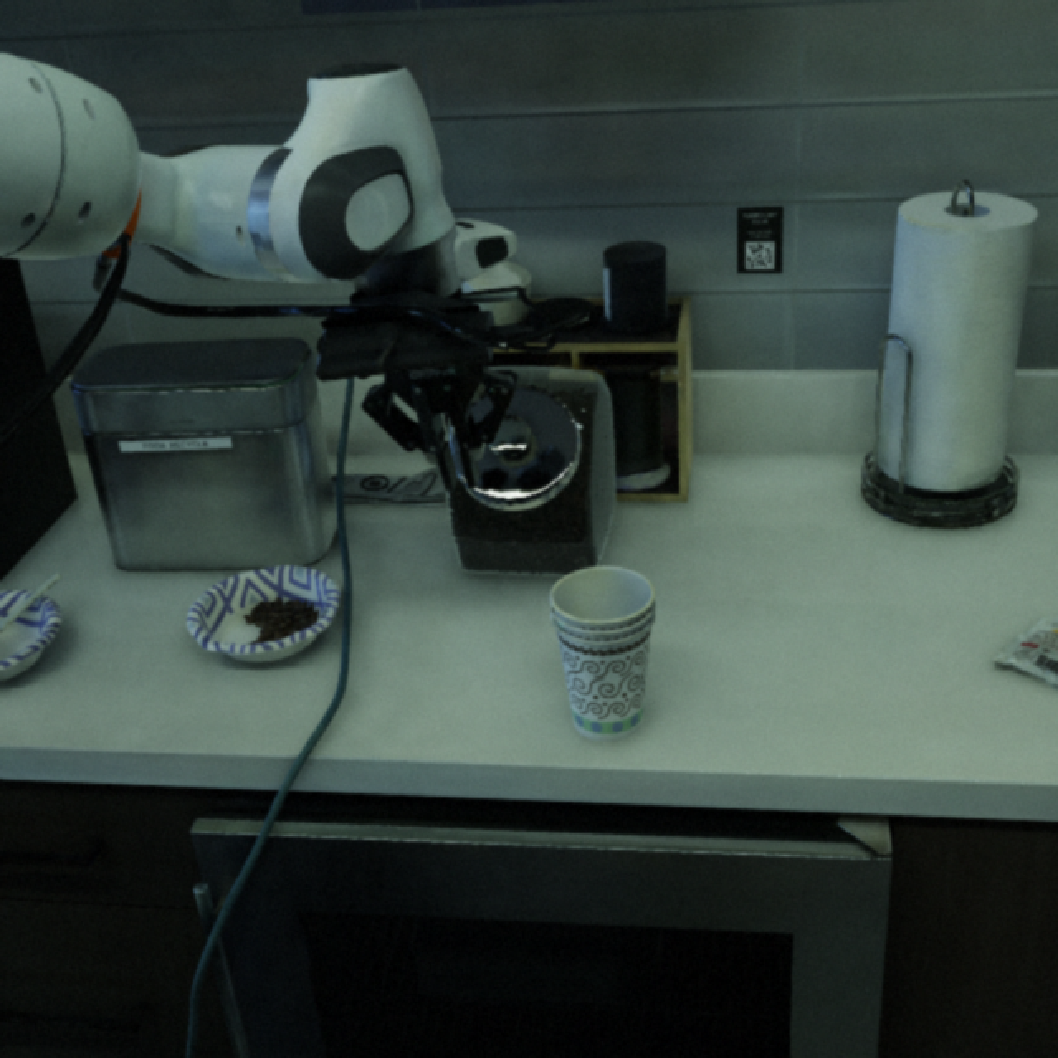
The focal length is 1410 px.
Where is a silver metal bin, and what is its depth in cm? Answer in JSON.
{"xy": [210, 480], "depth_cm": 146.9}
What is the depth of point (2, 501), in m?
1.53
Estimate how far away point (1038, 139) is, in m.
1.48
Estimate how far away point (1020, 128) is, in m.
1.48
